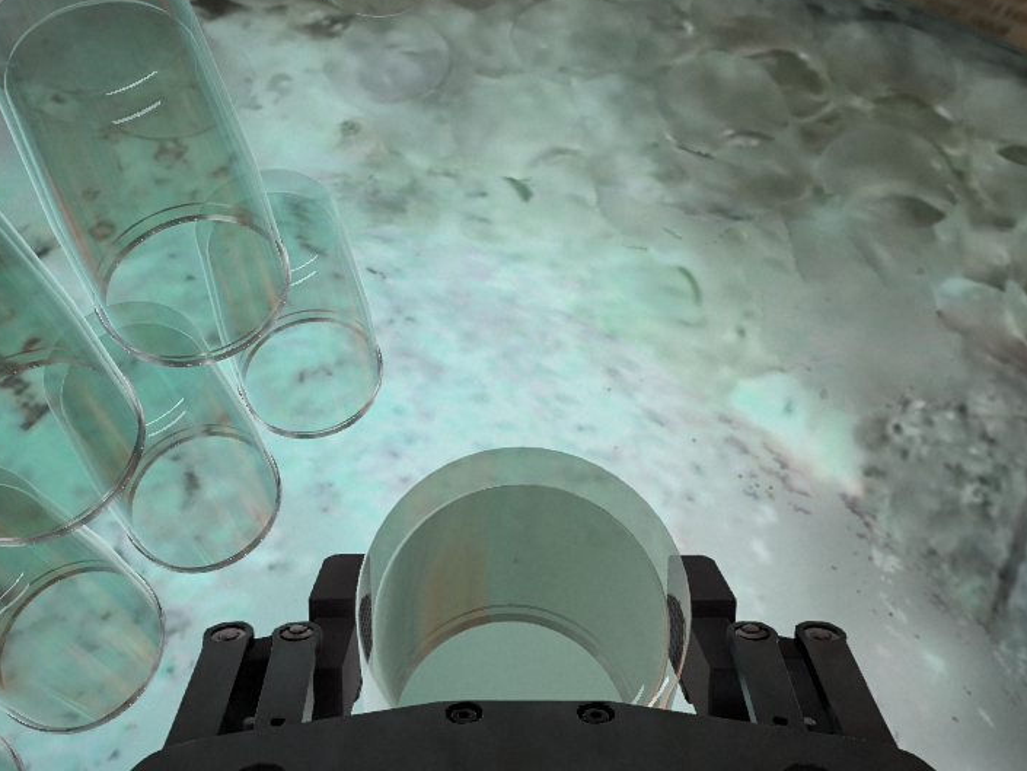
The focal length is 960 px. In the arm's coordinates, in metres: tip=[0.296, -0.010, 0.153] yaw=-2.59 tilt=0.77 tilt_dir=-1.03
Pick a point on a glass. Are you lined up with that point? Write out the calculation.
Glass: pixel (80, 88)
Going straight down, the gripper lands: below the image
Gap right in the image ≈ -0.102 m
Gap up in the image ≈ 0.119 m
Image right, in the arm's axes = (cos(yaw), sin(yaw)) = (cos(-2.59), sin(-2.59)) = (-0.852, -0.524)
Image up, in the arm's axes = (-sin(yaw), cos(yaw)) = (0.524, -0.852)
Move = gap right × image right + gap up × image up = -0.102 × (-0.852, -0.524) + 0.119 × (0.524, -0.852) = (0.149, -0.048) m
Target = tip + move = (0.296, -0.010) + (0.149, -0.048) = (0.445, -0.058) m
Length of the move = √(0.149² + (-0.048)²) = 0.157 m
Lined up (within 0.02 m)? 0.157 ≥ 0.02, so no
